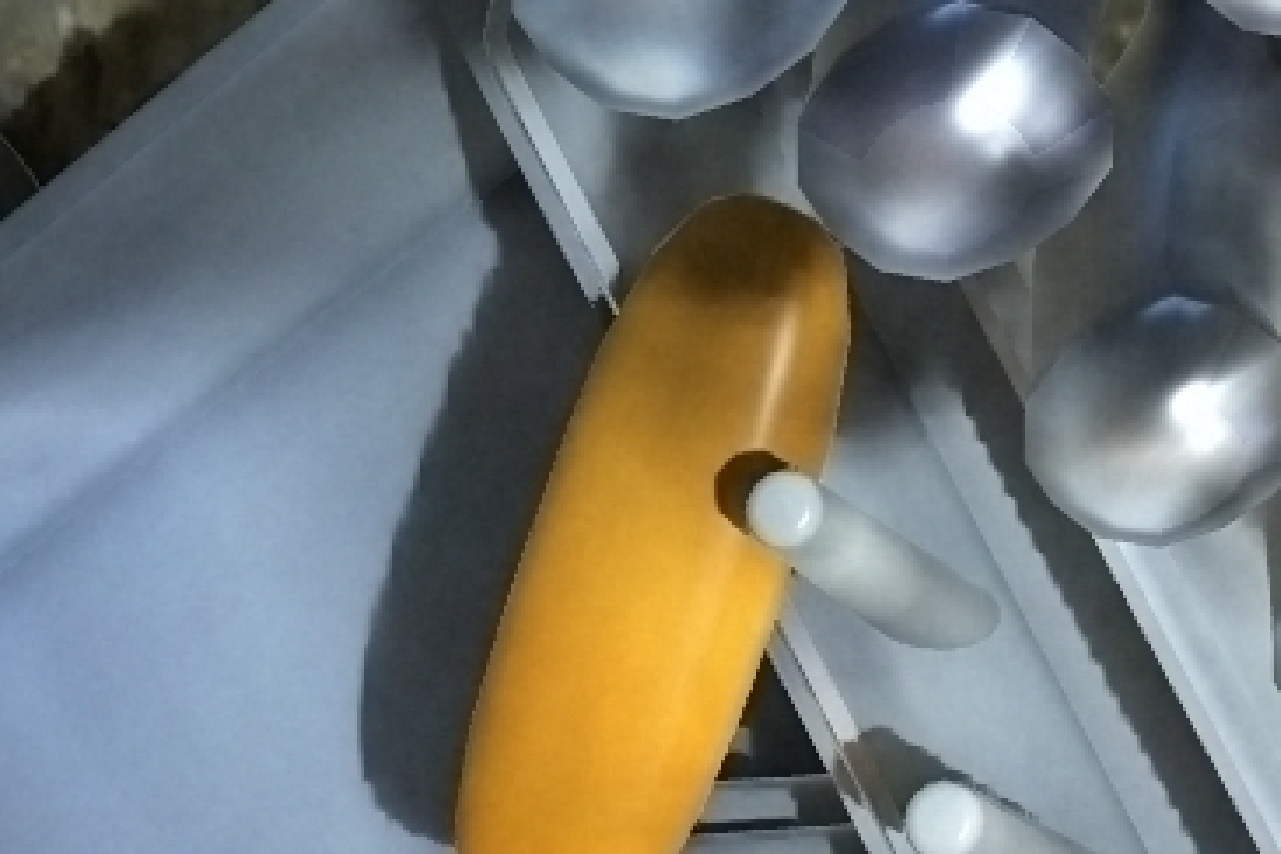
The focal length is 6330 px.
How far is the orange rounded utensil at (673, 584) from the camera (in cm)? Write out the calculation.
Physical span ≈ 3.0 cm
Opposite edges: (529, 536), (776, 619)
Apparent span = √((776 - 529)² + (619 - 536)²) = 261 px
Depth = focal length × physical span / apparent span = 6330 × 3.0 / 261 = 72.8 cm
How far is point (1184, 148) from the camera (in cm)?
51.7
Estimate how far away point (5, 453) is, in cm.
83.3
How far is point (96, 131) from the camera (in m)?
0.887
